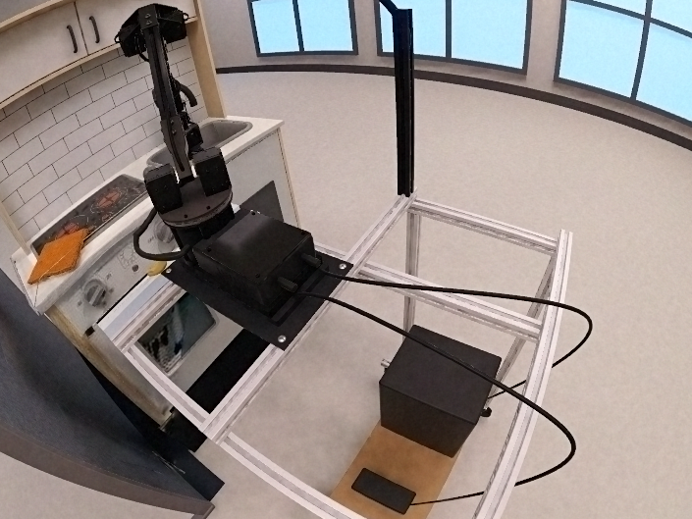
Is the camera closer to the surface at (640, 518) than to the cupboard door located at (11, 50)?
no

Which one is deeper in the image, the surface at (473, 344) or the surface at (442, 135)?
the surface at (442, 135)

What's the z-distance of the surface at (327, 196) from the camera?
174.1 cm

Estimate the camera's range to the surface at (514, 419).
27.8 cm

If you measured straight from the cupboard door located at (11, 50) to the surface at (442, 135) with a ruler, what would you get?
225.2 cm

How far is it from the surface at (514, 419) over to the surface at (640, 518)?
90.5 cm

